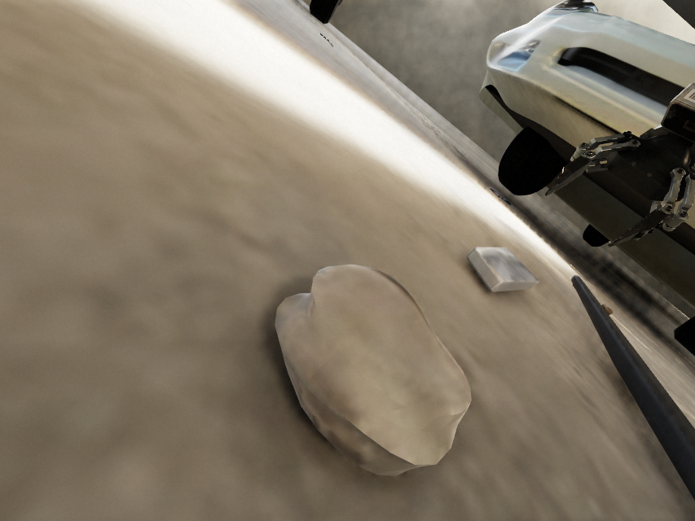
Along the viewing direction, how far away is the point at (595, 104)?
about 1354 mm
depth from camera for the tapered grey metal slab at (499, 274)
about 302 mm
I need to know: is the point at (398, 371) over 40 mm from the camera? (Y/N)
Y
